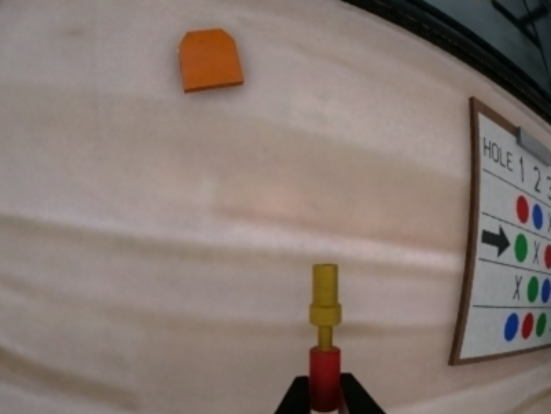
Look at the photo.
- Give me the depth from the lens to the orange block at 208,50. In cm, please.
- The distance between the lens and the orange block at 208,50 is 13.3 centimetres.
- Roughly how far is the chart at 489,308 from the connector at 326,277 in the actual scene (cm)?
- distance from the chart at 489,308 to the connector at 326,277 is roughly 15.6 centimetres
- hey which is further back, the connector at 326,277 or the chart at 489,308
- When the connector at 326,277 and the chart at 489,308 are compared by camera distance, the farther is the chart.
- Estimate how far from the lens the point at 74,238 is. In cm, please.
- The distance between the lens and the point at 74,238 is 11.3 centimetres.
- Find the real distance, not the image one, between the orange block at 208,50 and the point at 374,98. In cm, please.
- The straight-line distance between the orange block at 208,50 and the point at 374,98 is 9.2 centimetres.
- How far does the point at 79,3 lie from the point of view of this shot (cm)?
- The point at 79,3 is at a depth of 12.1 centimetres.
